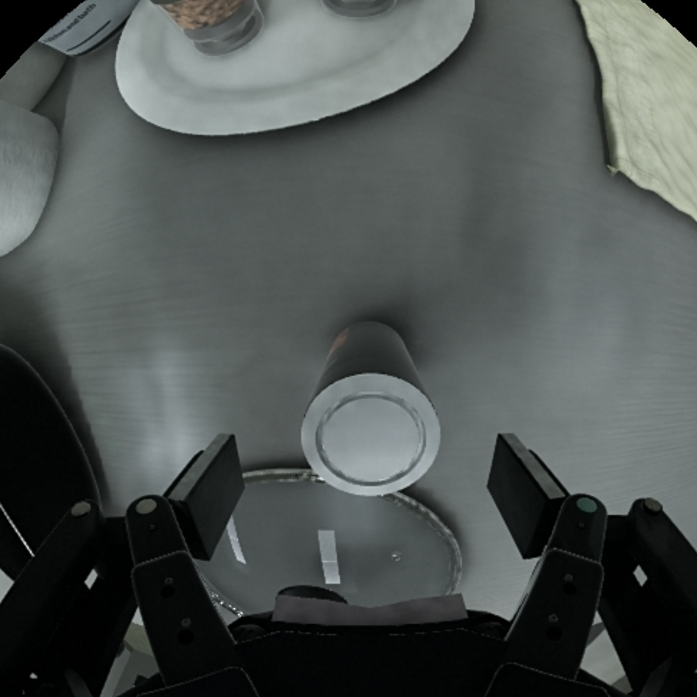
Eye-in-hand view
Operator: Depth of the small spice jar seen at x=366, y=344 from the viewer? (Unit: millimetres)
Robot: Looking through the camera, the small spice jar seen at x=366, y=344 is about 119 mm away.
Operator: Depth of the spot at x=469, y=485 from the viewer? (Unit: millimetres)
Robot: Looking through the camera, the spot at x=469, y=485 is about 195 mm away.
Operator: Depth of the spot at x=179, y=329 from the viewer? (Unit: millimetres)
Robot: Looking through the camera, the spot at x=179, y=329 is about 178 mm away.
